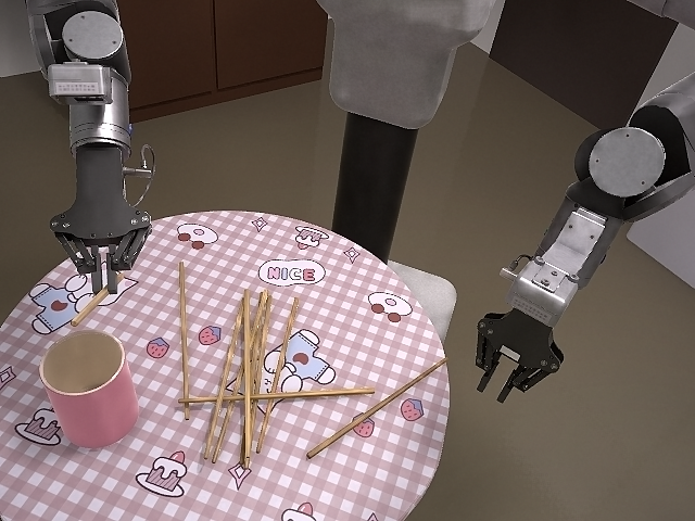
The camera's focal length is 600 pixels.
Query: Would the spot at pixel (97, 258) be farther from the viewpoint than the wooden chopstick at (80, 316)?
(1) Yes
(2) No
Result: 1
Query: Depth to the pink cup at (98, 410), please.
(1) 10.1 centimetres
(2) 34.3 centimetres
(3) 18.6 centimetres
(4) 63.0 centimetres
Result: 4
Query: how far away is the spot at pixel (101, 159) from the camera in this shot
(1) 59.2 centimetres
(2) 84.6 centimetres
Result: 1
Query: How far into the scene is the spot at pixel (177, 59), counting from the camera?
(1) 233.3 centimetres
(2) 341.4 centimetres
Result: 1
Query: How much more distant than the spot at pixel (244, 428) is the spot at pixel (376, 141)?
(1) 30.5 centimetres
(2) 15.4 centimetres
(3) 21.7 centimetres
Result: 1
